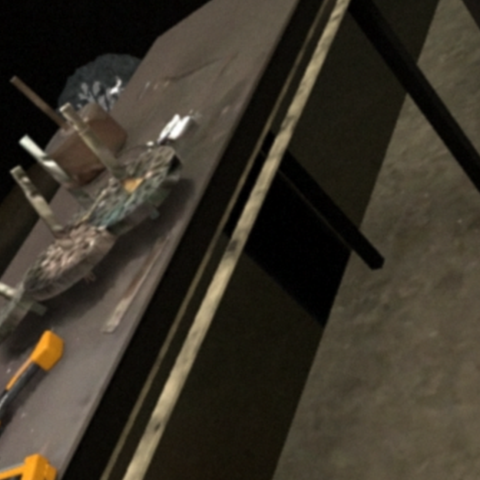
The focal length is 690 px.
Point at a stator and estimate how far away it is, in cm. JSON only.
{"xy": [146, 192], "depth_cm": 68.1}
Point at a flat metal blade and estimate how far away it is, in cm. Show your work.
Pixel: (155, 251)
Opposite edges: (106, 333), (167, 236)
Size in pixels = sqrt((167 - 106)^2 + (333 - 236)^2) = 115 px
Actual size: about 11.6 cm
Distance from the camera = focal length * actual size / size in pixels = 690 * 11.6 / 115 = 69.6 cm
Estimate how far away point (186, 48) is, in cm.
112.9
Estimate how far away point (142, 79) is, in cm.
120.5
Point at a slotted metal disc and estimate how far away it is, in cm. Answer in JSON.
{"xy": [59, 264], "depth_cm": 71.4}
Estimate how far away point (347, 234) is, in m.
1.553
